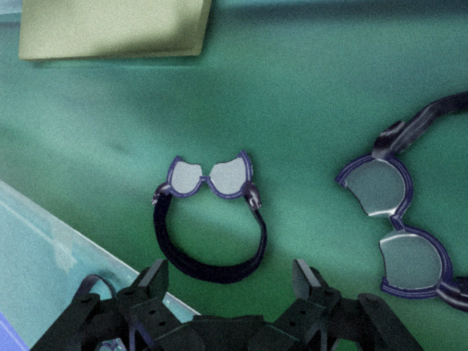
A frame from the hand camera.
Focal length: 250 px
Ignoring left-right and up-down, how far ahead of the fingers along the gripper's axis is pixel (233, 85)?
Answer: 13.4 cm
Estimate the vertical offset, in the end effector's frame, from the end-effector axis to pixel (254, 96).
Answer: 14.5 cm up
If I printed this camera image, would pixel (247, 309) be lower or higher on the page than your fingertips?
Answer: lower
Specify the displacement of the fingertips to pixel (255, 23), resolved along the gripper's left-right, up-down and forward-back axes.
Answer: 2.7 cm to the right; 22.6 cm up; 12.4 cm forward
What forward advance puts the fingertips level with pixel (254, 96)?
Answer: 12.0 cm
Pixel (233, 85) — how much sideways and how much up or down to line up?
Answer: 0.2 cm to the right; 16.2 cm up
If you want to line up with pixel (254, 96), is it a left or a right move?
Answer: right
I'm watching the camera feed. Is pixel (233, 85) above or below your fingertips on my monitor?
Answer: above
